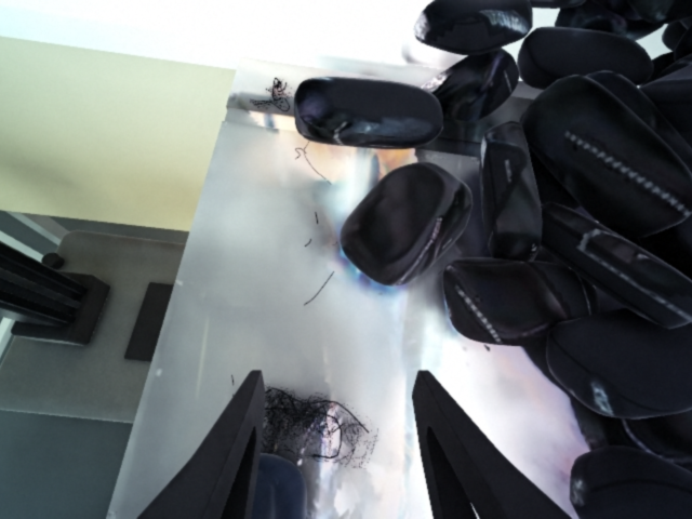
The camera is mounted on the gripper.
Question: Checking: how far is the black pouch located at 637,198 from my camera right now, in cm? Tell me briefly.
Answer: About 22.9 centimeters.

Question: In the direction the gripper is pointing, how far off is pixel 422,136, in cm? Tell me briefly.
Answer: Looks like 26.5 centimeters.

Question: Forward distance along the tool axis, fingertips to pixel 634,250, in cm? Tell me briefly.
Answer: 12.4 centimeters more.

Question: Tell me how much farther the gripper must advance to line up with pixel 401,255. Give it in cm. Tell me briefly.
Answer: About 14.8 centimeters, forward only.

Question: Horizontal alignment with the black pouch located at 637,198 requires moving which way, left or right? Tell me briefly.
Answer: Right, no doubt.

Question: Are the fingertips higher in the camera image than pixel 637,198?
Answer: No.

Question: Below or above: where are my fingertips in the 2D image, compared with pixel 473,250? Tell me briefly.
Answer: In the 2D image, the fingertips are below pixel 473,250.

